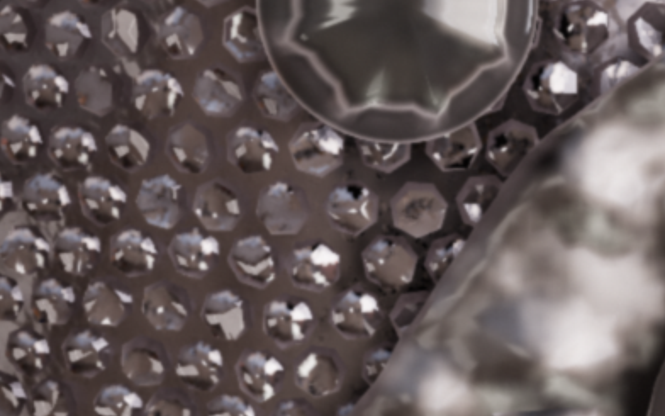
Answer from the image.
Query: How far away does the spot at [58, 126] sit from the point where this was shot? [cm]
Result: 21.2
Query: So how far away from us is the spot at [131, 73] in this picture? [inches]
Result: 8.1
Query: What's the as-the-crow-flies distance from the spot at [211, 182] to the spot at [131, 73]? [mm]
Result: 26
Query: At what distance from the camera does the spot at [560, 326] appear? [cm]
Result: 18.2
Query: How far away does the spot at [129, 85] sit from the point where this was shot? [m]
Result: 0.206
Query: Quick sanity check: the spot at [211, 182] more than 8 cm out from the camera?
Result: yep
